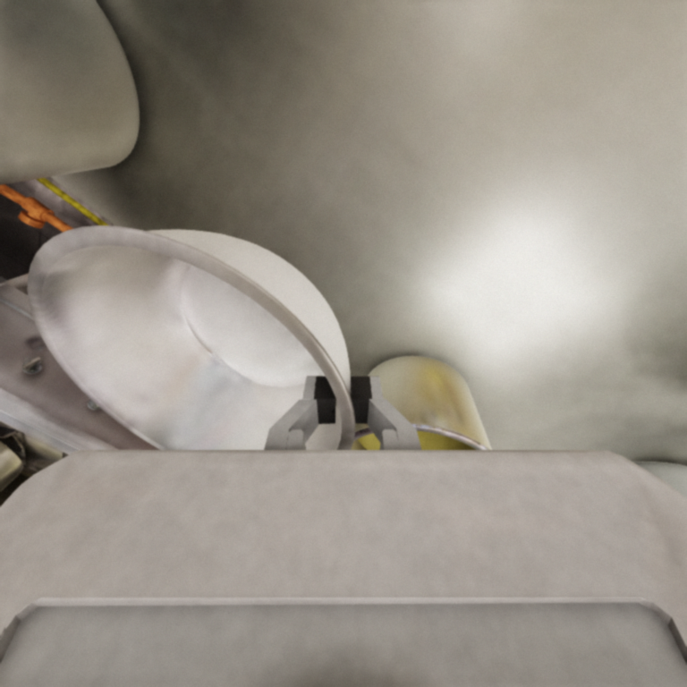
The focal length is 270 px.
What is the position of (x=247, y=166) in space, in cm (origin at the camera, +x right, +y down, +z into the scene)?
(-6.5, -12.0, 18.5)

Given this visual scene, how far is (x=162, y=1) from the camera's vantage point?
14.5 centimetres

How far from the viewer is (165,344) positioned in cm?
18.4

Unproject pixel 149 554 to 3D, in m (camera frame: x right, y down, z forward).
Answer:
(-0.049, 0.053, 0.068)

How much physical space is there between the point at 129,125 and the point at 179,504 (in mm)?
225

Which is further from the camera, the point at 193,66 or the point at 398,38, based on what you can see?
the point at 193,66

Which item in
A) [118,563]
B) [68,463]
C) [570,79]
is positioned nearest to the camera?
[118,563]

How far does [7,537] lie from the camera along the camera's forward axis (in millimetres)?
71

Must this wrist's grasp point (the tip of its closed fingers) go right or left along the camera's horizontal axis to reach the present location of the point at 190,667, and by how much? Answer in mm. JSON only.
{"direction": "left", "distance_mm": 31}

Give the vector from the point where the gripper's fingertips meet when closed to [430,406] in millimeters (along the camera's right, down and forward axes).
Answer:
(61, 23, 47)

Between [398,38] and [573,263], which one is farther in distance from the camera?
[573,263]

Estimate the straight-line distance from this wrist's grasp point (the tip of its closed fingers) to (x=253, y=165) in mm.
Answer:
159

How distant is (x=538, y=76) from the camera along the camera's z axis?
0.440ft

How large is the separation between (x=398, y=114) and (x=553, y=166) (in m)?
0.09

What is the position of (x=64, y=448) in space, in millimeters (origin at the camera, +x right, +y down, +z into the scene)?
(-706, 266, 688)

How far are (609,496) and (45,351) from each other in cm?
113.3

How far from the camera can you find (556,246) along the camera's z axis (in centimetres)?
17.5

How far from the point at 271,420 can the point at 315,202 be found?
15.8cm

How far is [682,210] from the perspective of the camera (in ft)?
0.50

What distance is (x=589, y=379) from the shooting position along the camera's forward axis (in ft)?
0.75

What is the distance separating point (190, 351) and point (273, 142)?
15.1 centimetres

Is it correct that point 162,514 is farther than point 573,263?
No

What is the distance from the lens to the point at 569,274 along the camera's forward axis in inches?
7.22

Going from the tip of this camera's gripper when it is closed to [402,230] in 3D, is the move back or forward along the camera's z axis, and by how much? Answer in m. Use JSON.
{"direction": "forward", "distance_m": 0.046}

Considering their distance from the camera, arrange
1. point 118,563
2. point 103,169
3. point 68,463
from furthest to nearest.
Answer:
point 103,169 → point 68,463 → point 118,563

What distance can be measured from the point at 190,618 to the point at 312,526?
0.103ft

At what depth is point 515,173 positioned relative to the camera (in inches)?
6.21
